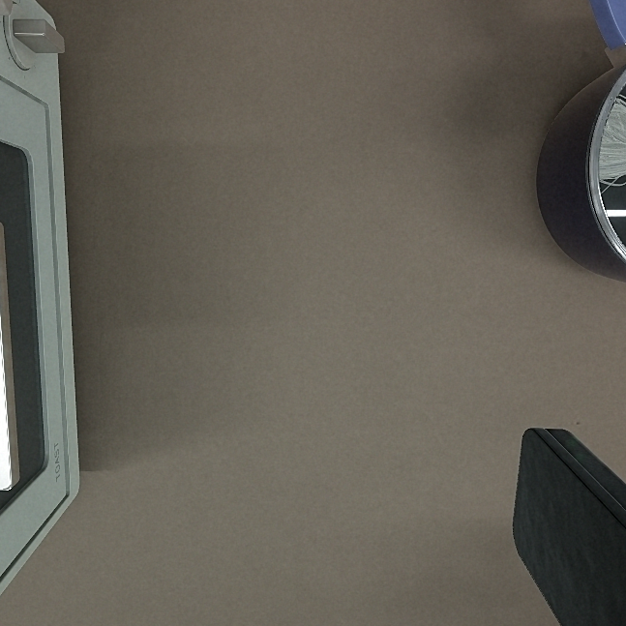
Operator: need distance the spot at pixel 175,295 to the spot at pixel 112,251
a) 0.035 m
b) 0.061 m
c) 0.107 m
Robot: b
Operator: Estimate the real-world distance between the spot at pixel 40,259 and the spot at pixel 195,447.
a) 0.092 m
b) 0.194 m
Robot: b
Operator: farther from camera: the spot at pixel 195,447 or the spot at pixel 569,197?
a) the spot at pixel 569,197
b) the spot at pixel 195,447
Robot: b
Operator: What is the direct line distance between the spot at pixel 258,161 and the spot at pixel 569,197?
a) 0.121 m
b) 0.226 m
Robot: b
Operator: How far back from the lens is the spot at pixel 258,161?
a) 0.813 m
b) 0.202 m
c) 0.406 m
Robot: c
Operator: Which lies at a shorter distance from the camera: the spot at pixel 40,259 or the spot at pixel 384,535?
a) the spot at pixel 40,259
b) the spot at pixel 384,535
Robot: a
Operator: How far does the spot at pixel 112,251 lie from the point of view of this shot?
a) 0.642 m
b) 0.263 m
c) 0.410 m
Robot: c
